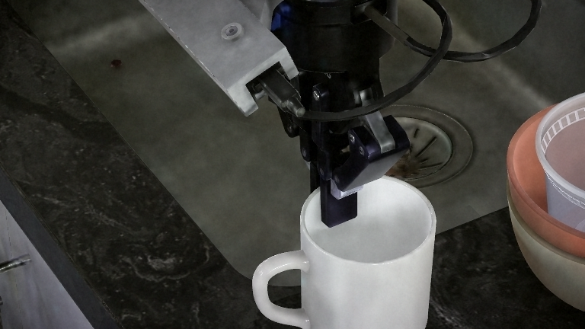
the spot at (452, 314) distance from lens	46.8 inches
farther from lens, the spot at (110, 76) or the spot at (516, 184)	The spot at (110, 76)
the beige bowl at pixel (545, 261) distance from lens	44.6 inches
